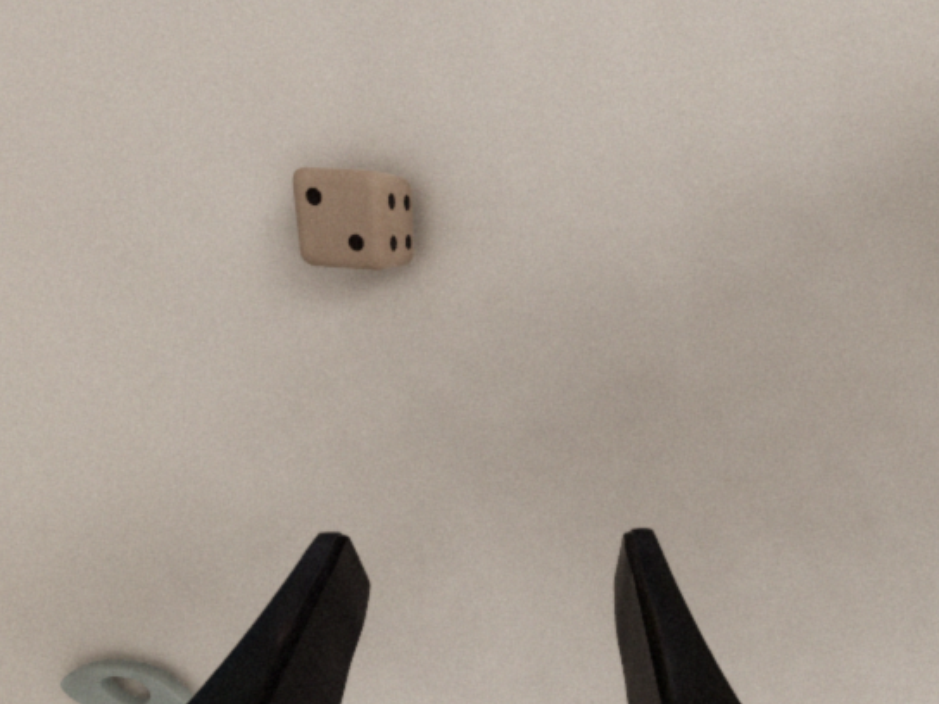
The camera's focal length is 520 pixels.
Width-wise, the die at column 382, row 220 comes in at 3.7 centimetres.
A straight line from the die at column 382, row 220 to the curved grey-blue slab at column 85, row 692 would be 33.0 centimetres long.
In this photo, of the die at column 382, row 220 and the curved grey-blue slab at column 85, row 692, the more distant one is the curved grey-blue slab.
